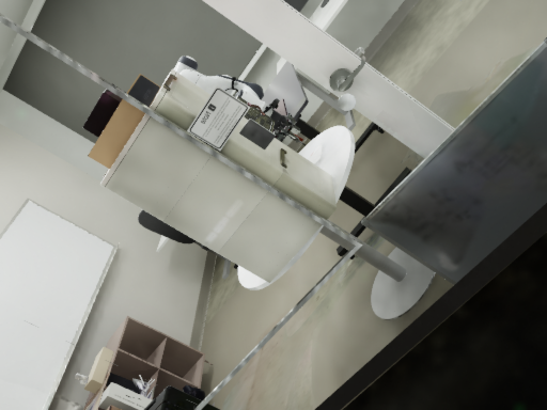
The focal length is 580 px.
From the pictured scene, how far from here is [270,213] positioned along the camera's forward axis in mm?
2333

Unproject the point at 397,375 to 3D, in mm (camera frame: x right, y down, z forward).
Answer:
(570, 780, 2663)

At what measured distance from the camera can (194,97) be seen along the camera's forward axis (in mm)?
2268

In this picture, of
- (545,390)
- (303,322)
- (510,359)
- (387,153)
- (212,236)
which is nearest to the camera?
(545,390)

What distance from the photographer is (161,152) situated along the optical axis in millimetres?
2203

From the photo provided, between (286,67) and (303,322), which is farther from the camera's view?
(286,67)

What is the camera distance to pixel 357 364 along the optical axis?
298.7 cm

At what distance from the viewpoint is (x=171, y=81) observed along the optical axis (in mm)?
2215

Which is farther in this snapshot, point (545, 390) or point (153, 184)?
point (153, 184)

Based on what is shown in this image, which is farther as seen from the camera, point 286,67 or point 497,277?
point 286,67

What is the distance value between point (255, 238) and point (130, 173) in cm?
56.5

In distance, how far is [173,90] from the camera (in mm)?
2190

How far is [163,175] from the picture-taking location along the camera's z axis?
7.393ft

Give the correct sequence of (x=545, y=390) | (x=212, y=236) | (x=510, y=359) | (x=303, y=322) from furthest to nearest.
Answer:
1. (x=303, y=322)
2. (x=212, y=236)
3. (x=510, y=359)
4. (x=545, y=390)

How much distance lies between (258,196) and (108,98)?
0.69 meters

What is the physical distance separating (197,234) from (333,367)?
126.5 cm

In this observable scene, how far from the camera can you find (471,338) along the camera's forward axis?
238.2cm

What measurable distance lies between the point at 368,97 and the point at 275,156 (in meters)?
0.44

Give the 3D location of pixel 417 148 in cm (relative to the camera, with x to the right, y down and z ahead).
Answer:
(60.3, -23.5, 243.9)

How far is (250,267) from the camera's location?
2.47 m

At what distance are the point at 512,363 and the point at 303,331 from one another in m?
1.72

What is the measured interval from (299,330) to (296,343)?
0.304 ft

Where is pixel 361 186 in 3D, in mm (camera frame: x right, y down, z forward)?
(625, -133, 4123)
